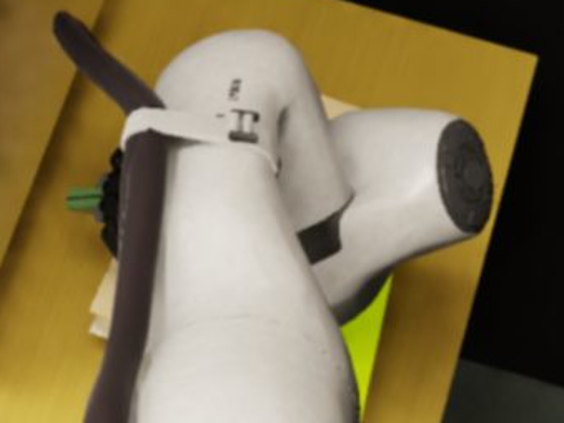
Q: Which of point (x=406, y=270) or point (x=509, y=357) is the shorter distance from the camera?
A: Point (x=406, y=270)
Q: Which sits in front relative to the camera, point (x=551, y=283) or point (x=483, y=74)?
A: Point (x=483, y=74)
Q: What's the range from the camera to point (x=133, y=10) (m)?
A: 1.66 m
